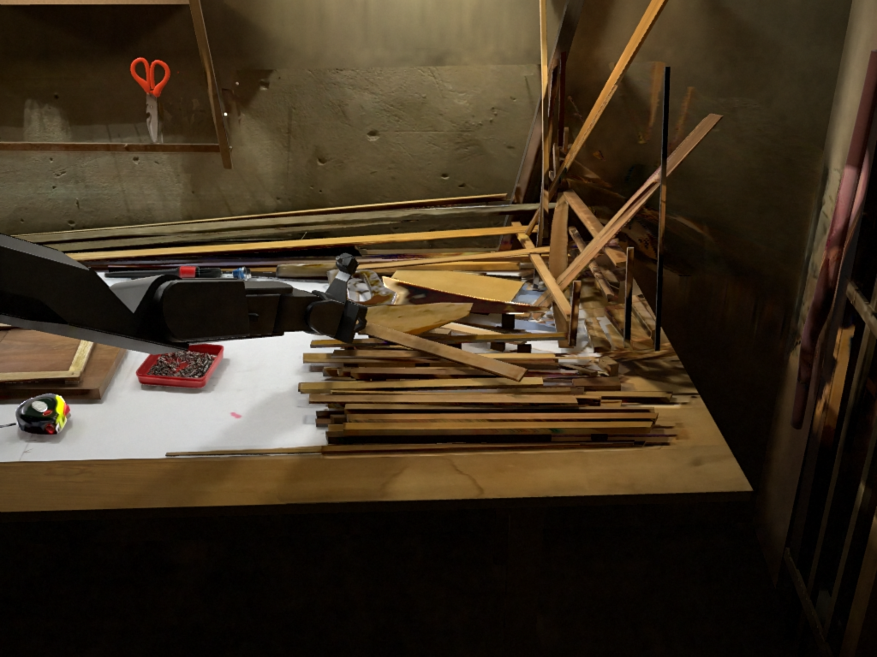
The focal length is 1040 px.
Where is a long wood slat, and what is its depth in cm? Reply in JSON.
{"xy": [266, 245], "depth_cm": 208.1}
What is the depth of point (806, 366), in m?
2.112
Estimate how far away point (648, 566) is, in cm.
247.6
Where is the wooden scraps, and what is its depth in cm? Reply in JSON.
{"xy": [638, 338], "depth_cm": 183.1}
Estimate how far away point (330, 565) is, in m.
2.469
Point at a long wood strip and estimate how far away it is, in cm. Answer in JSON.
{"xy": [435, 349], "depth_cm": 172.6}
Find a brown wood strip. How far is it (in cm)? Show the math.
Pixel: (388, 427)
Opposite edges: (343, 429), (652, 427)
Size in pixels = sqrt((652 - 343)^2 + (429 - 427)^2) = 309 px
Real size ≈ 46.3 cm
Distance from the camera = focal length * real size / size in pixels = 1040 * 46.3 / 309 = 155.8 cm
